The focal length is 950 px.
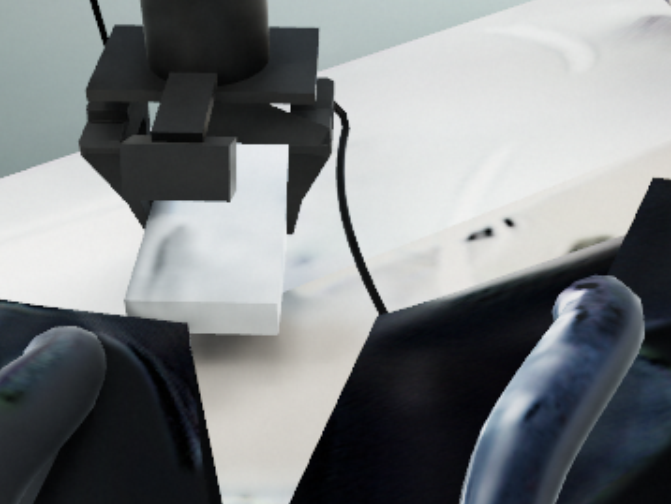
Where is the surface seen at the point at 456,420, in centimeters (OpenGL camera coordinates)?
(3.5, -4.9, -27.7)

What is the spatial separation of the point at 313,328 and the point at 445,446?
0.778ft

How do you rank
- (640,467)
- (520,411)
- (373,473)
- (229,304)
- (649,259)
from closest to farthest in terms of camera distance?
1. (520,411)
2. (640,467)
3. (373,473)
4. (649,259)
5. (229,304)

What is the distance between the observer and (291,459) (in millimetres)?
438

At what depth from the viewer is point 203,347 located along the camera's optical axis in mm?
492

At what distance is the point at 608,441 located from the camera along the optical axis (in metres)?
0.24

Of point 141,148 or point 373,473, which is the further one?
point 141,148

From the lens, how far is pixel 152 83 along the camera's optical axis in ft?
1.39

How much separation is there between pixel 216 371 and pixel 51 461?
0.690 ft

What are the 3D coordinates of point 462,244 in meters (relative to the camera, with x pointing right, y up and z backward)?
(0.074, 0.004, -0.561)

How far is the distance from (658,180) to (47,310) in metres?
0.21

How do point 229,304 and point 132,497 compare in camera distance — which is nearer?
point 132,497

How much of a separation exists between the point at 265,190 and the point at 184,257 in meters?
0.07

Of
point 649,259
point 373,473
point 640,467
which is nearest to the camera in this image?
point 640,467

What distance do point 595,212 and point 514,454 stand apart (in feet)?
1.32

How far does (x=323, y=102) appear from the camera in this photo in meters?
0.46

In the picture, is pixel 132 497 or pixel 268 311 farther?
pixel 268 311

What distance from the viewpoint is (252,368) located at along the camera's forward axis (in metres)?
0.48

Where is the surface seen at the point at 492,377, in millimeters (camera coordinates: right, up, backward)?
(47, -38, -288)

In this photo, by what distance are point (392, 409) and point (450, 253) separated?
28.0 cm

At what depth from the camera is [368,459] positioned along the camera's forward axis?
0.885 feet

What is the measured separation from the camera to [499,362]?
0.29 metres

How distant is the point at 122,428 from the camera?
0.893ft
